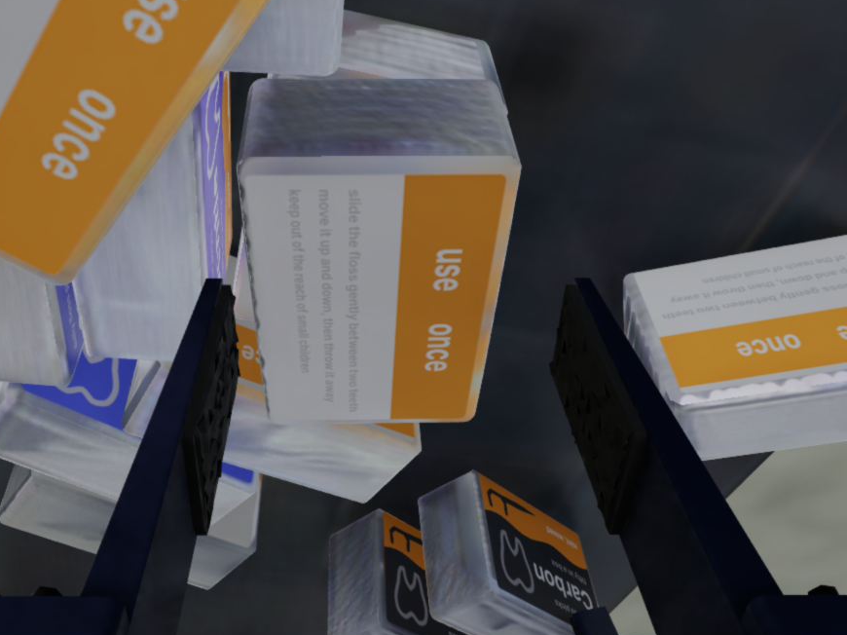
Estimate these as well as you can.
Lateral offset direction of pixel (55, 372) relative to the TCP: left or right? Measured against the claw, pixel (55, 372) lies left.
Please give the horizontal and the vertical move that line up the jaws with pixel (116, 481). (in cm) Getting the TCP in line with pixel (116, 481) takes 8.6 centimeters to the left and 8.0 centimeters down.
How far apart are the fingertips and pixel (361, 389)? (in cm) The gap between the jaw tips and pixel (361, 389) is about 2.5 centimeters.
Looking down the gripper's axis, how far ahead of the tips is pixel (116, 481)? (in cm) Measured along the approach axis, the fingertips are short of pixel (116, 481) by 3.0 centimeters.
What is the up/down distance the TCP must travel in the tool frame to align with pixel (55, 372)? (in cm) In the tool frame, pixel (55, 372)'s up/down displacement from the approach line is 2.8 centimeters down.
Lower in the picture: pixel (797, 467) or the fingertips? Pixel (797, 467) is lower in the picture.
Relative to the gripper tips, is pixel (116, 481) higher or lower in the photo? In the photo, pixel (116, 481) appears lower than the gripper tips.
